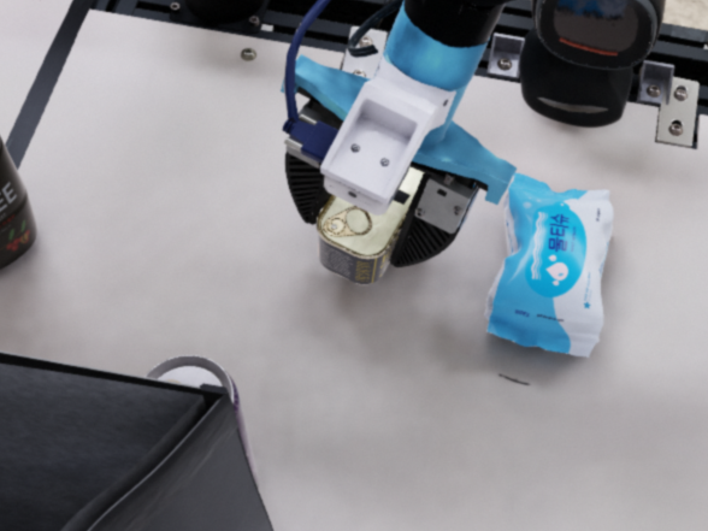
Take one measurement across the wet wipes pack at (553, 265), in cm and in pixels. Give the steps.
True size: about 7.1 cm
Endpoints: (507, 257), (601, 274)
Apparent size = sqrt((601 - 507)^2 + (274 - 257)^2) = 96 px
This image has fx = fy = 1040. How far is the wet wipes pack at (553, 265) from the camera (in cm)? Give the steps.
Depth = focal length * true size / apparent size = 1040 * 7.1 / 96 = 76.9 cm
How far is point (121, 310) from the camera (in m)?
0.756
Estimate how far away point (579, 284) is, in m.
0.751
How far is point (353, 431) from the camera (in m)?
0.727
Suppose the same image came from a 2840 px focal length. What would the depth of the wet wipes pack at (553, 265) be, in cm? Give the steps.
Depth = focal length * true size / apparent size = 2840 * 7.1 / 96 = 210.0 cm
